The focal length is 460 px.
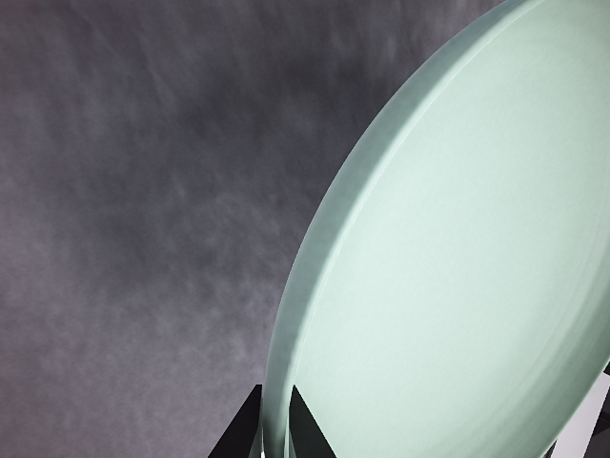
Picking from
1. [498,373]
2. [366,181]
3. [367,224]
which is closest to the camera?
[366,181]

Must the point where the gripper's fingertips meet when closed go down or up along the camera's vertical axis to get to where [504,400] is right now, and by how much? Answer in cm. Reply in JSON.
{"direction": "down", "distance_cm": 3.6}

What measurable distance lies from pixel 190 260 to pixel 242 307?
44 millimetres

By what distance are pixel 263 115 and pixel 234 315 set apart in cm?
10.5

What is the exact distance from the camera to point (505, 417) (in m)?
0.218

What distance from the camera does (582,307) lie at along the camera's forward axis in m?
0.223

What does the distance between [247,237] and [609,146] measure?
16.1cm

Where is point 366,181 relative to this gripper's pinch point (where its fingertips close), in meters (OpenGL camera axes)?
(0.019, 0.054, 0.031)

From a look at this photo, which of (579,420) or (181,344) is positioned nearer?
(181,344)

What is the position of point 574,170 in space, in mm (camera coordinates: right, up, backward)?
(109, 24, -189)

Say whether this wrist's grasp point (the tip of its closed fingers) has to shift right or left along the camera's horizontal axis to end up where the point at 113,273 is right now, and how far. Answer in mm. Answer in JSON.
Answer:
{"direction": "left", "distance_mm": 77}

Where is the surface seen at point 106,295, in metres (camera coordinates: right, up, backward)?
(-0.088, -0.029, -0.199)

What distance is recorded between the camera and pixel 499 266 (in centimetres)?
18.2

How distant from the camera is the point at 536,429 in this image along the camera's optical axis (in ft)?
0.713

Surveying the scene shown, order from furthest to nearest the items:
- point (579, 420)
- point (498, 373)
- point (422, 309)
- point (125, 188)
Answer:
1. point (579, 420)
2. point (498, 373)
3. point (125, 188)
4. point (422, 309)

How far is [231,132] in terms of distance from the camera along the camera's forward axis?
204mm

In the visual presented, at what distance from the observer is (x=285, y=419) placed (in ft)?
0.311

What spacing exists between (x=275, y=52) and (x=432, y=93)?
13.2 cm

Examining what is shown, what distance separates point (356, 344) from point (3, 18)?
157mm

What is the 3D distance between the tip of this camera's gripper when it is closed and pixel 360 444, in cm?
6.5

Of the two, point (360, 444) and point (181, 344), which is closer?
point (360, 444)

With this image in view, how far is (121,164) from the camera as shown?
0.183 m

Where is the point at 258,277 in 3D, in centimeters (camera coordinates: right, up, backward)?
(-2.5, -2.6, -24.1)

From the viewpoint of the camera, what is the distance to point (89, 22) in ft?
0.525

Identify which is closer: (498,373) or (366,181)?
(366,181)

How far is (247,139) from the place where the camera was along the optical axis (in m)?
0.210

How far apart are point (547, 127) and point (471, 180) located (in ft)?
0.137
